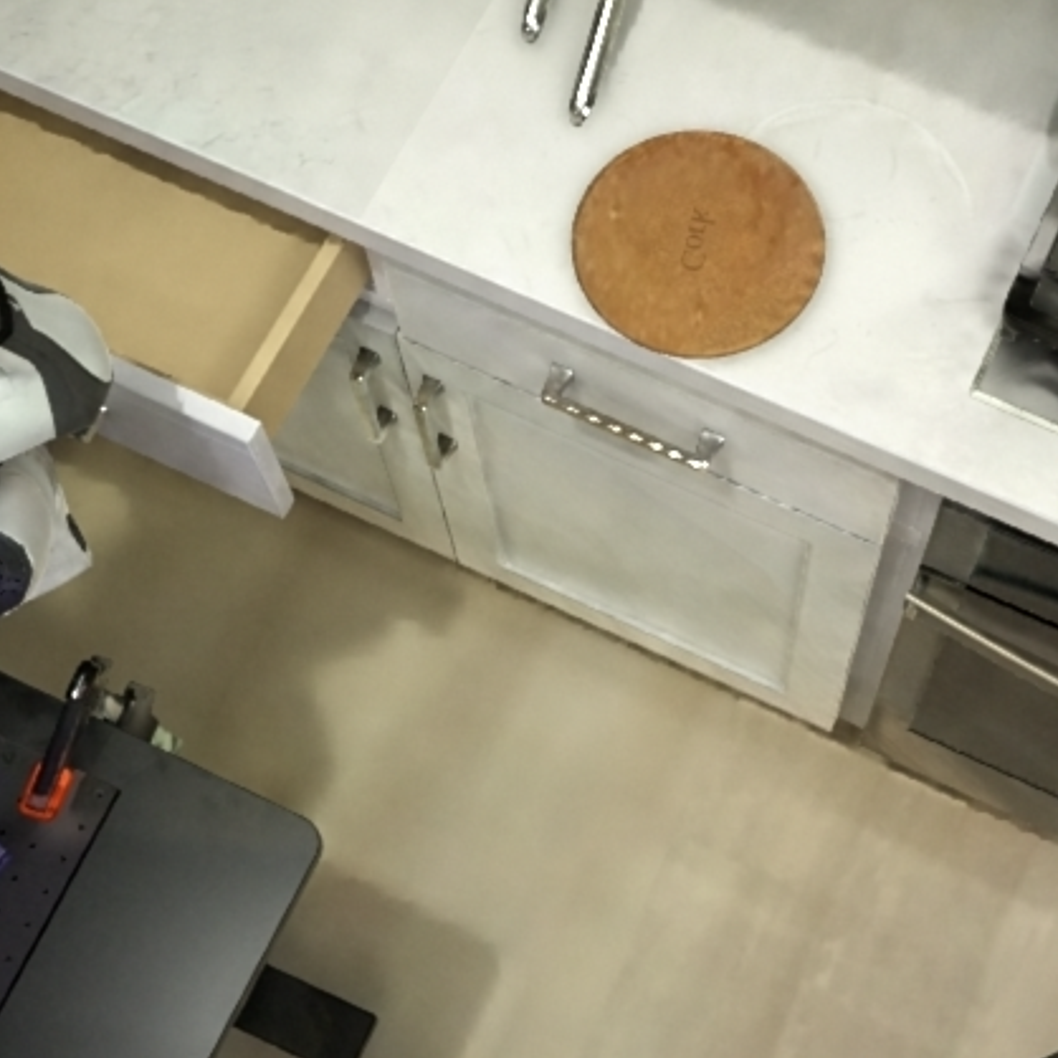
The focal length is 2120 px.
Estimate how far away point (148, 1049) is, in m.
1.497
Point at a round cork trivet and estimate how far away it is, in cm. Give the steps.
Position in the image: (651, 246)
Endpoints: (572, 244), (825, 244)
Span in pixels = 825 − 572 = 253 px
Physical span ≈ 18.3 cm
Depth = focal length × physical span / span in pixels = 2120 × 18.3 / 253 = 153.3 cm
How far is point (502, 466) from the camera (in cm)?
197.9
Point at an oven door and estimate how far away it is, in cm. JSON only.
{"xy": [985, 677], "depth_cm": 183.4}
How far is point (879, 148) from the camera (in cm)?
158.3
